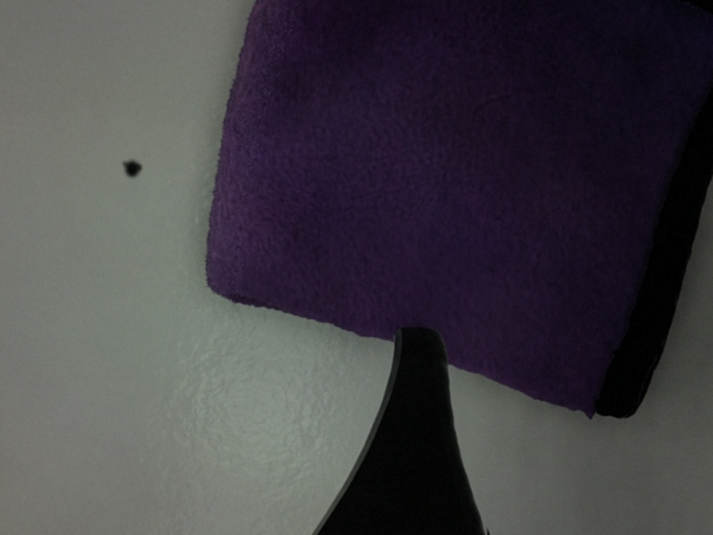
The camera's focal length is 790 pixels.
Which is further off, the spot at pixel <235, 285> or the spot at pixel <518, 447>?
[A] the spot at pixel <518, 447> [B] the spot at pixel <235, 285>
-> [A]
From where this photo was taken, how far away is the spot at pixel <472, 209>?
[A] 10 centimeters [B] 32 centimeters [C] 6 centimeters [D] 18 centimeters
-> [D]
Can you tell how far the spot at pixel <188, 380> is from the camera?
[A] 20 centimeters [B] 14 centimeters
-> [A]
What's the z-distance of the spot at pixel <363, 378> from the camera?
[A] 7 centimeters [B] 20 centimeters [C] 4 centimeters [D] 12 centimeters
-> [B]
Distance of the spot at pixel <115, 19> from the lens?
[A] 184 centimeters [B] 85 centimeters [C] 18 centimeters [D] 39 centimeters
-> [C]
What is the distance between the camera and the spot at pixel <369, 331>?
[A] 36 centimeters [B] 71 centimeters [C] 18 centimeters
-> [C]
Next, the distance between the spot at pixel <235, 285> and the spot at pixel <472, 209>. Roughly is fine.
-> 6 centimeters
